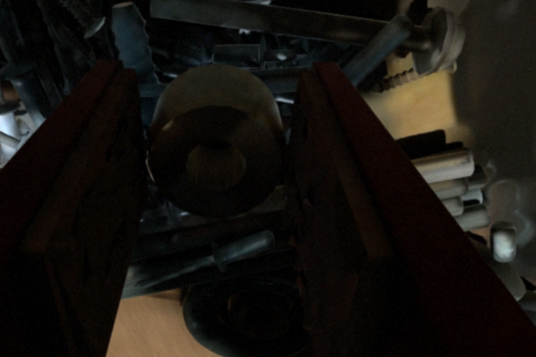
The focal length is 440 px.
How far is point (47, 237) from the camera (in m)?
0.033
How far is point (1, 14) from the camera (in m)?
0.100
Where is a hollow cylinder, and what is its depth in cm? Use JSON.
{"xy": [234, 135], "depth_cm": 6.4}
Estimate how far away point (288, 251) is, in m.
0.129
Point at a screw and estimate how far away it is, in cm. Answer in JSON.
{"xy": [65, 0], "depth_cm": 8.9}
